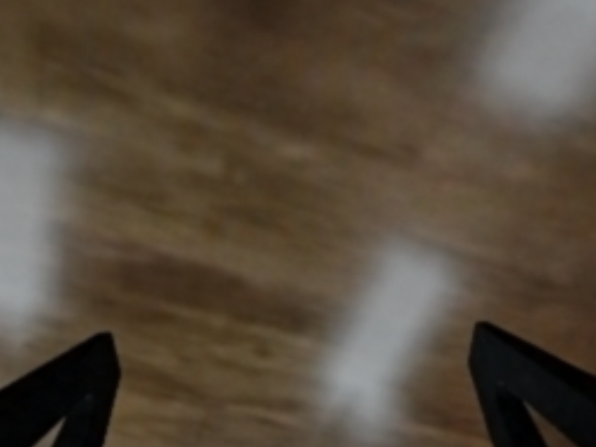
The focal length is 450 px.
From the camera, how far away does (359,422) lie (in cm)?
61.8

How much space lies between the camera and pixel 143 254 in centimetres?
48.6

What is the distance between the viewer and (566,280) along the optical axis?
48.2cm

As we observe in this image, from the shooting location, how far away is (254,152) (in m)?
0.42

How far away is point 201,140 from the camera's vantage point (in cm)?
41.5

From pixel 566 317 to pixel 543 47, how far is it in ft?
1.00

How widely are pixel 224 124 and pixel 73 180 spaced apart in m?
0.17

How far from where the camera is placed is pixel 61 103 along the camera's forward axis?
1.317ft

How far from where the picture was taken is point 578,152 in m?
0.41

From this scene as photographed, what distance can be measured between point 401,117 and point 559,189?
0.563ft

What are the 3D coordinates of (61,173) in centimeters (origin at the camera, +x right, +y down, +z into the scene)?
(-23.0, -5.0, 43.8)

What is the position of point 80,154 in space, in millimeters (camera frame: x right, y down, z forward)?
(-207, -67, 427)

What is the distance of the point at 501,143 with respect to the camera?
405mm

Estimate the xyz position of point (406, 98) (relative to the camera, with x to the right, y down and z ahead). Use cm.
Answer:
(9.4, -10.9, 38.8)

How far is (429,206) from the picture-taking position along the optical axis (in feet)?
1.45

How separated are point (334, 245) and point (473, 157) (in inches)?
6.31

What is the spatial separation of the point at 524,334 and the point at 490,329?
0.48 meters
